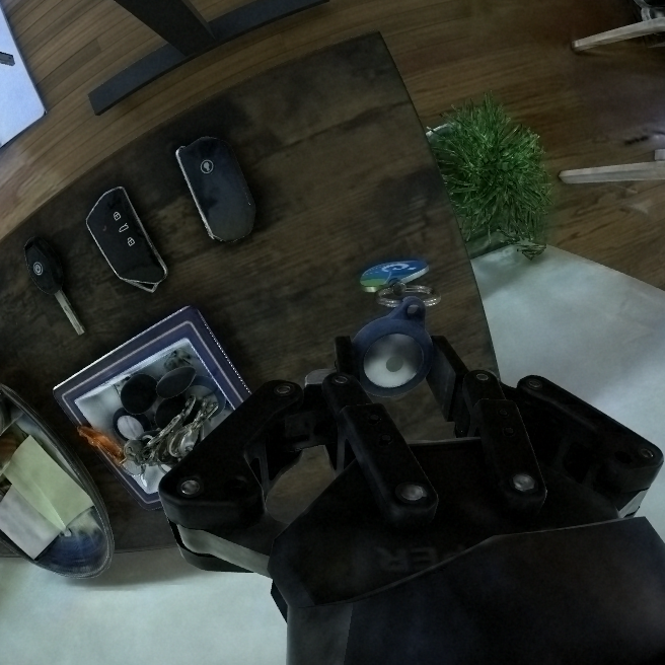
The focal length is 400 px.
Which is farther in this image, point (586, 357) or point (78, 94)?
point (78, 94)

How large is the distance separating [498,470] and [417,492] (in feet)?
0.070

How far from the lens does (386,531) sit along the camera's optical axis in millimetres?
72

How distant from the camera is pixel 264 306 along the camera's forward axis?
0.895ft

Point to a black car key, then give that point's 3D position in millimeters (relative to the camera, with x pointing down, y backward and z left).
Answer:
(46, 264), at (-52, -244, 218)

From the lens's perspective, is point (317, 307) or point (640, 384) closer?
point (317, 307)

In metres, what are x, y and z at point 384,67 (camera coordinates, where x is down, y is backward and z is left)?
(-0.171, -0.214, -0.035)

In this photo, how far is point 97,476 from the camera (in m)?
0.335

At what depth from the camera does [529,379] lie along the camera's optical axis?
127 millimetres

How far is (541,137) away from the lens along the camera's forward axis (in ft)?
2.921

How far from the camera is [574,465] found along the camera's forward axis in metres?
0.110

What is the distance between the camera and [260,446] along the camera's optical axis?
0.102 meters

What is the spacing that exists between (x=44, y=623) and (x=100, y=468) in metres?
0.256

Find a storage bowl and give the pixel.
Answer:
(87, 530)

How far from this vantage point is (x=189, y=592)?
0.319m

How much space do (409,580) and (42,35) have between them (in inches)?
57.67

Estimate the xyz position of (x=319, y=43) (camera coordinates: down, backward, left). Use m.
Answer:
(-0.726, -0.808, 0.026)

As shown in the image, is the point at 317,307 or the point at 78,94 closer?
the point at 317,307

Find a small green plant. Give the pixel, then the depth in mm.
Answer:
(467, 189), 540 mm

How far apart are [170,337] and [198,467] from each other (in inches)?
7.42
